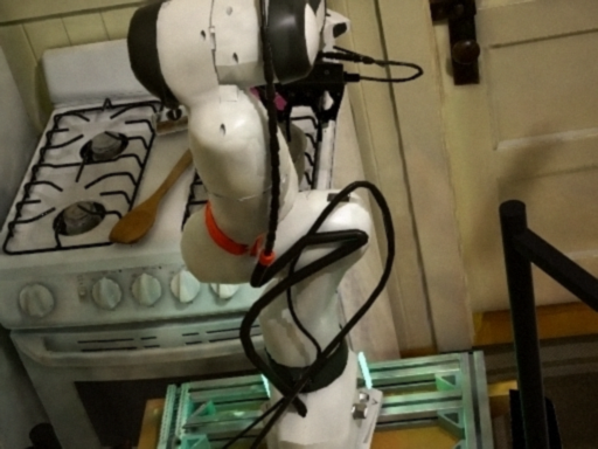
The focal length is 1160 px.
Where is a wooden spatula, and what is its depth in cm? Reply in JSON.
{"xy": [133, 228], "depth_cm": 204.8}
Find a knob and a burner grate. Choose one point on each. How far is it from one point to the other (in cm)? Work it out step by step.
Knob: at (106, 290), depth ≈ 200.3 cm
Burner grate: at (34, 172), depth ≈ 223.6 cm
Difference in the image plane ≈ 27.8 cm
Depth difference = 223.6 − 200.3 = 23.3 cm
Total distance = √(difference in the image plane² + depth difference²) = √(27.8² + 23.3²) = 36.3 cm
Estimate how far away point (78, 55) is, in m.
2.397
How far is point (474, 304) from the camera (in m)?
3.012
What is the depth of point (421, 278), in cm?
281.4
